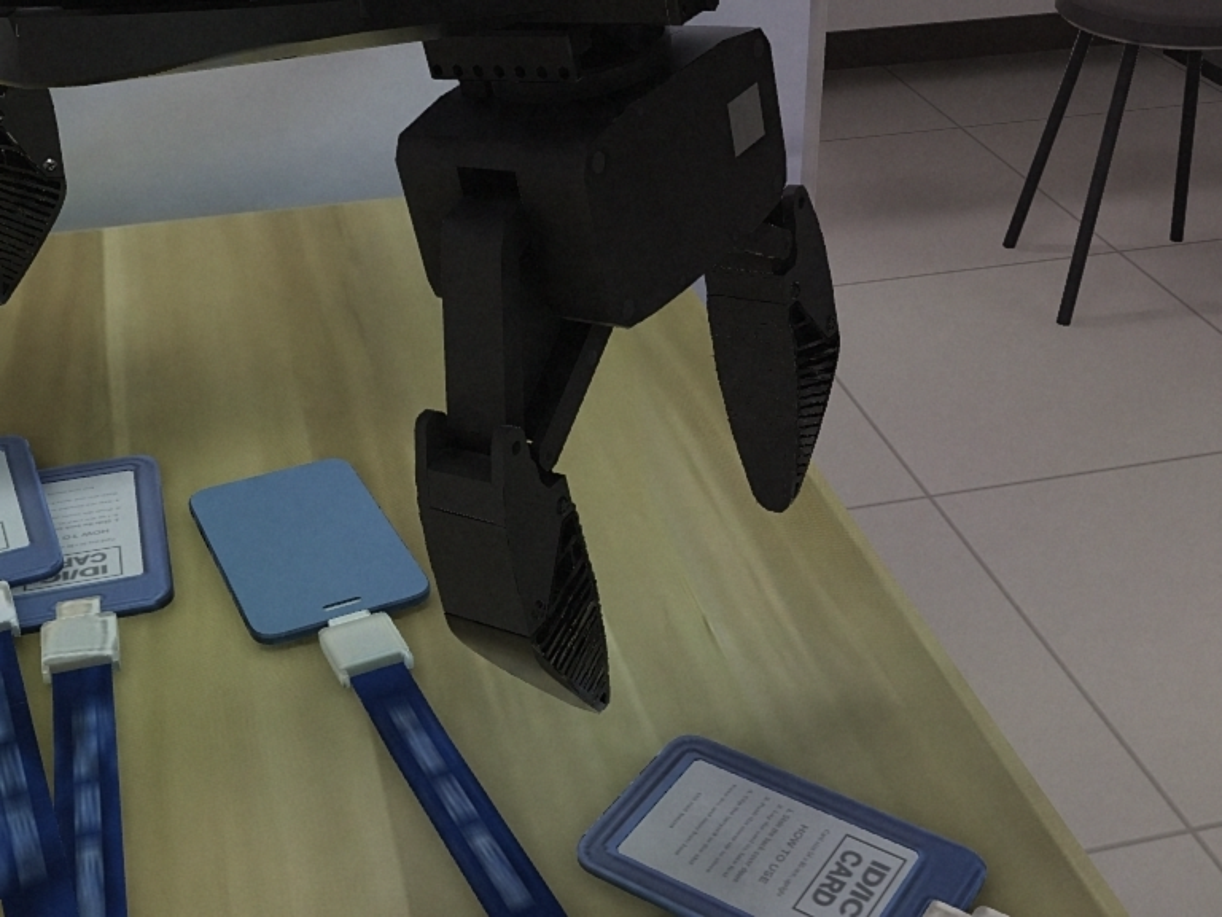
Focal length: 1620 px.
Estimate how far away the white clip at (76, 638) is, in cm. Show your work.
Real size ≈ 2.7 cm
Opposite edges: (41, 644), (119, 632)
Size in pixels = √((119 − 41)² + (644 − 632)²) = 79 px
Distance from the camera = focal length × real size / size in pixels = 1620 × 2.7 / 79 = 55.4 cm
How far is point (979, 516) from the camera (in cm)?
198.9
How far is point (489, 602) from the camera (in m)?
0.376
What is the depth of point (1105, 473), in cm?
207.1
